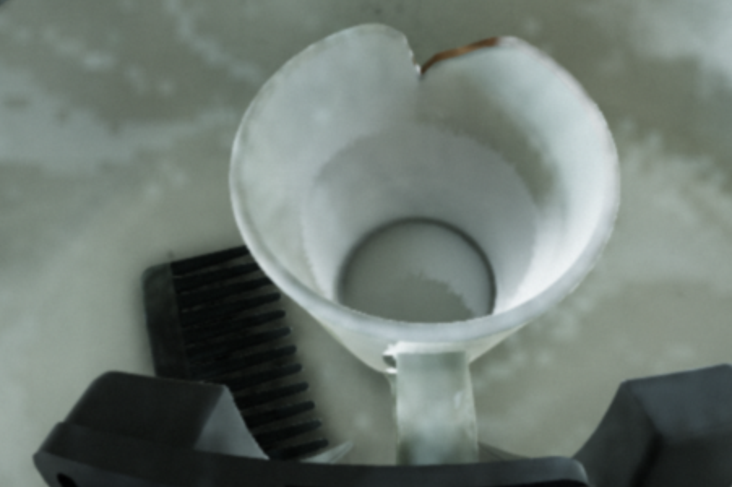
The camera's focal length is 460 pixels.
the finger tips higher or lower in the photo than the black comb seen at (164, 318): Lower.
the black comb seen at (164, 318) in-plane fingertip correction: 10.2 cm to the left, 2.8 cm up.
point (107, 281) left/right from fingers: 13.7 cm to the left.
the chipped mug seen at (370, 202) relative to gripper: 1.5 cm to the left, 6.7 cm up, 7.0 cm forward.
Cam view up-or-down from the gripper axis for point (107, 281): Up.
